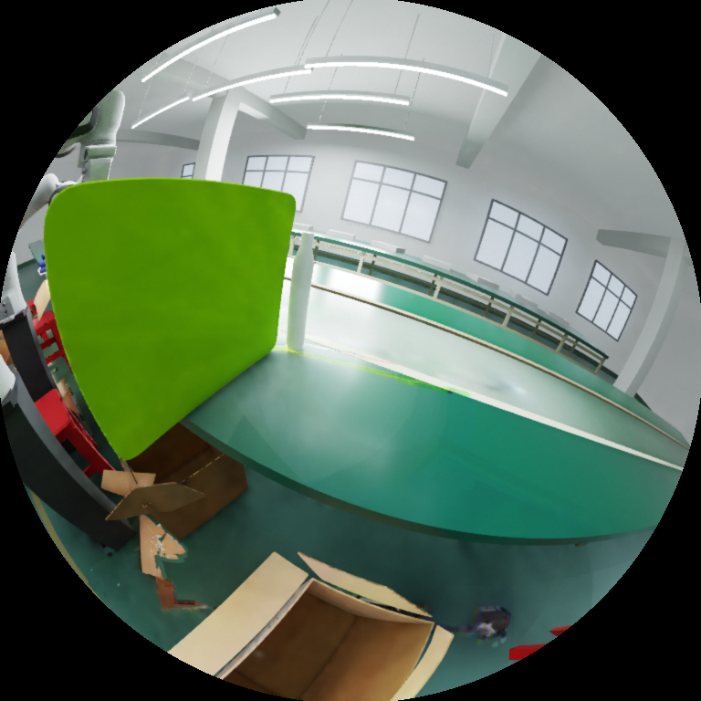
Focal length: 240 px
### Find how much deeper the spot at pixel 453,378 is than the spot at pixel 155,274 in this image. I need it in cm. Round it.
43 centimetres

### Find the depth of the brown carton at 356,623. I need it in cm. Round it.
44 centimetres

### Is the distance from the camera to the lime green board at 194,247 smaller than the distance from the camera to the spot at pixel 406,330? (Y/N)
Y

### Estimate how far from the lens the spot at pixel 353,284 is. I need it in cm. Round it.
116 centimetres

### The spot at pixel 207,454 is it farther from camera than the spot at pixel 243,312? (Y/N)
Y

### What distance is there between the spot at pixel 207,454 and the lime green board at 194,247? I need it in cm. Round it.
105 centimetres

